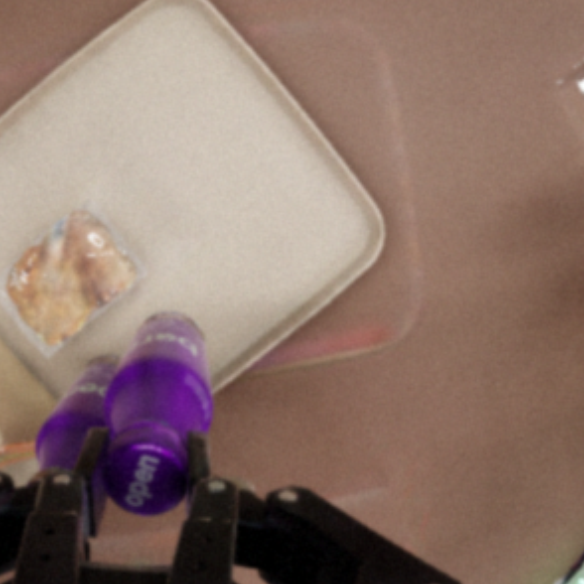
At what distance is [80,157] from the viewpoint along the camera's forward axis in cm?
32.2

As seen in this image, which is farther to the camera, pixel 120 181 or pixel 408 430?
pixel 408 430

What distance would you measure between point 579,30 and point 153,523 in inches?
25.63

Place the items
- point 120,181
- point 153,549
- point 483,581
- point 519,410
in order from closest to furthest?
point 120,181 → point 153,549 → point 519,410 → point 483,581

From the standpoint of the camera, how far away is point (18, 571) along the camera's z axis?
0.218ft

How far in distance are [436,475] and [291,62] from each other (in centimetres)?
39.0

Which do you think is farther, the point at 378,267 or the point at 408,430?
the point at 408,430

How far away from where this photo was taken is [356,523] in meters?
0.10

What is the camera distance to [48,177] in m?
0.32

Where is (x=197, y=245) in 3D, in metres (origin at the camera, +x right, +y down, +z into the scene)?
(-0.070, -0.035, 0.350)

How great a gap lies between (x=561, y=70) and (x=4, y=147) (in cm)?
52.0

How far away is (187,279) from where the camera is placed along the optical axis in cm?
35.1

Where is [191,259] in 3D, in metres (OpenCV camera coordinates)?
(-0.074, -0.024, 0.350)

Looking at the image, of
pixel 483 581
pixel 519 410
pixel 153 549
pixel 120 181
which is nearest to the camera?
pixel 120 181

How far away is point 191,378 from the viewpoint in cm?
19.5

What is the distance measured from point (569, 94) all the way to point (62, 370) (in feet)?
1.77

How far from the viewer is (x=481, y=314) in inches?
16.27

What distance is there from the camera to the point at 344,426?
39.9 centimetres

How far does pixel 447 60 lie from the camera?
14.85 inches

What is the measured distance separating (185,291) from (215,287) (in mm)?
23

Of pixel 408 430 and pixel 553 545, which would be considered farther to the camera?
pixel 553 545

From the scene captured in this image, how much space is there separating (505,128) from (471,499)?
0.36m

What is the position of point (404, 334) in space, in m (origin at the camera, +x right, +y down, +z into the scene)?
(0.095, 0.036, 0.399)
